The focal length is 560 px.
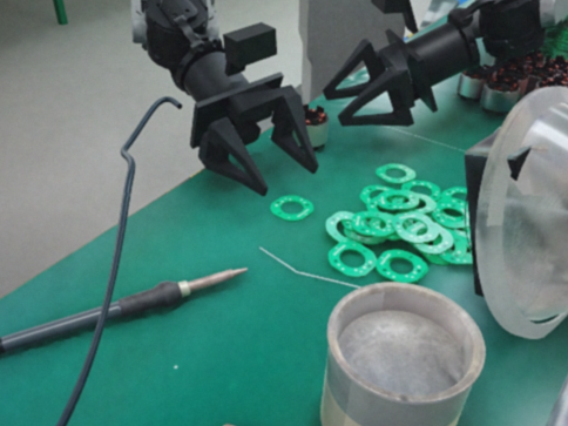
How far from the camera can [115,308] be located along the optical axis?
16.78 inches

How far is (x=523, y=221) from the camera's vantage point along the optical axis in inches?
14.11

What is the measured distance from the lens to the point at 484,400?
14.84 inches

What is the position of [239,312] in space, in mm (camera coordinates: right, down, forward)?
(-35, 79, 442)

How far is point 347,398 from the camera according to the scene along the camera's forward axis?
0.306 meters

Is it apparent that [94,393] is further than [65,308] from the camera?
No

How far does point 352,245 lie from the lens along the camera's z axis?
0.502 meters

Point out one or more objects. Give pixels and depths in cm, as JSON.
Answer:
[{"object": "green ring circuit board", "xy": [293, 217], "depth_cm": 54.2}, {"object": "black cable", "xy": [67, 414], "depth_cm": 23.5}, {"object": "soldering iron", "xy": [162, 296], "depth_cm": 43.4}, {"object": "round container", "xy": [391, 360], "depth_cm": 32.6}]

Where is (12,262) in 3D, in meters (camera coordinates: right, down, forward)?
(-0.783, 0.142, 1.607)

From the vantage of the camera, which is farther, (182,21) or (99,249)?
(182,21)

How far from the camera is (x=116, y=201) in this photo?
6.105 feet

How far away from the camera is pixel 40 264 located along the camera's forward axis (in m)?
1.600

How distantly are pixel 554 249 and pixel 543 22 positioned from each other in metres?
0.346

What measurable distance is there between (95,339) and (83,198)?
1.687 m

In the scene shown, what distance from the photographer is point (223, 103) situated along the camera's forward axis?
545 mm

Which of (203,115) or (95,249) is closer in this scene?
(95,249)

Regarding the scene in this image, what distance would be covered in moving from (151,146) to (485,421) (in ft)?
6.417

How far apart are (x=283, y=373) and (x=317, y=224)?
17.9 cm
